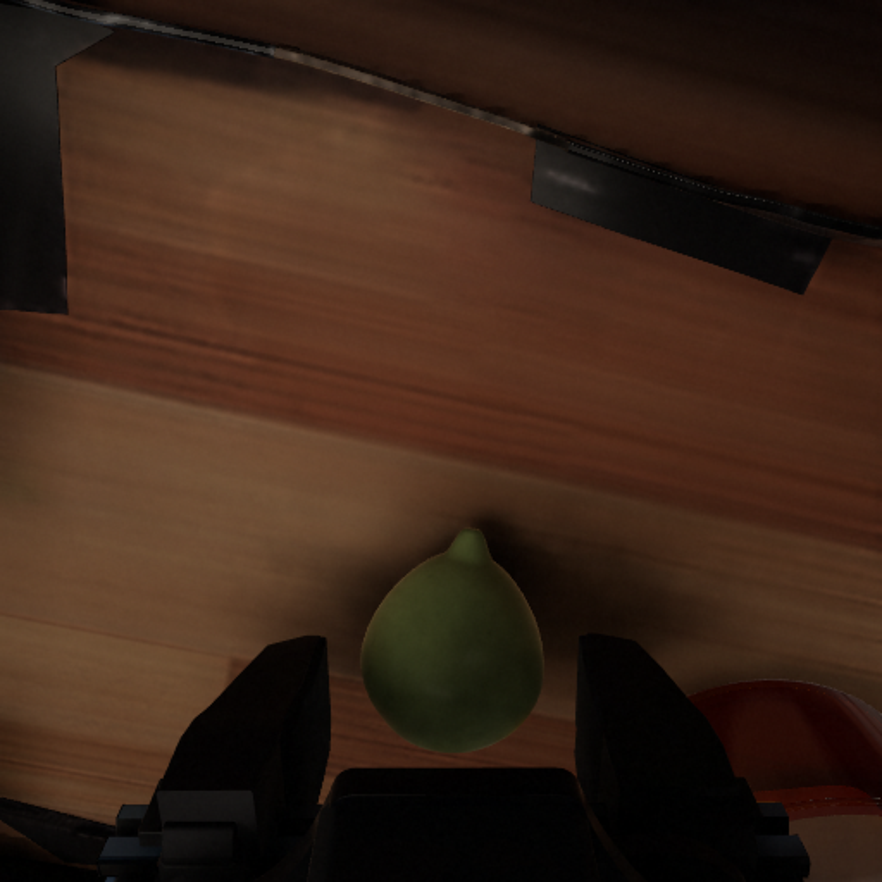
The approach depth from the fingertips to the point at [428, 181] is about 1.5 cm.
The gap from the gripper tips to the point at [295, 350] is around 7.0 cm.
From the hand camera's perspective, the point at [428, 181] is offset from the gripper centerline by 9.2 cm up.
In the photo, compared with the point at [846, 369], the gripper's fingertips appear lower.
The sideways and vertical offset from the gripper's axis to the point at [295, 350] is 2.9 cm left and 6.2 cm up.
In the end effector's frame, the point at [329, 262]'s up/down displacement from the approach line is 7.8 cm up.
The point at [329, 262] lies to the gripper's left.
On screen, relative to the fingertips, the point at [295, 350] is higher.
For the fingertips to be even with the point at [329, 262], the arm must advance 1.6 cm.
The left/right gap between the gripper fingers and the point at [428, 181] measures 0.4 cm left.
